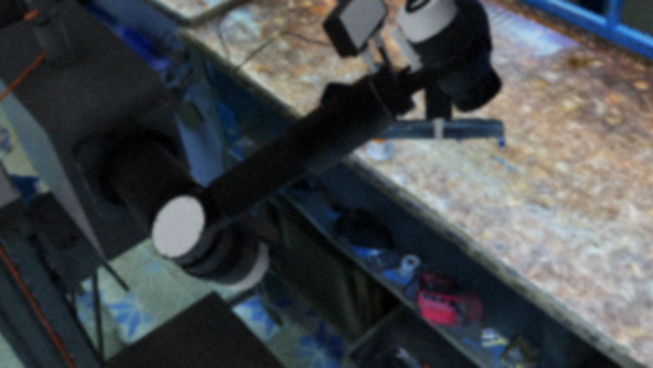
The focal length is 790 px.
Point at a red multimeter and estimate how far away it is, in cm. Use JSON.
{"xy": [443, 306], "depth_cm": 157.6}
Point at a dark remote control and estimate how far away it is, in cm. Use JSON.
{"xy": [488, 128], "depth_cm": 136.4}
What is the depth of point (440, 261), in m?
1.70
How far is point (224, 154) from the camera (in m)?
2.08
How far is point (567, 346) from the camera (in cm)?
126.3
